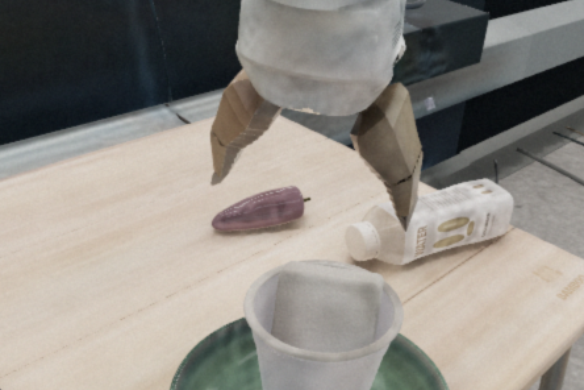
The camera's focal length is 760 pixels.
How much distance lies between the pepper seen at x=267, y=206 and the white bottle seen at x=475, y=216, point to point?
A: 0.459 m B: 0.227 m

B

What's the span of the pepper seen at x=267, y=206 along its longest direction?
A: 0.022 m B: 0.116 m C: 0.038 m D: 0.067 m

B

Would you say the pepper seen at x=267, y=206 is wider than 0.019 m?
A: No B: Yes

B

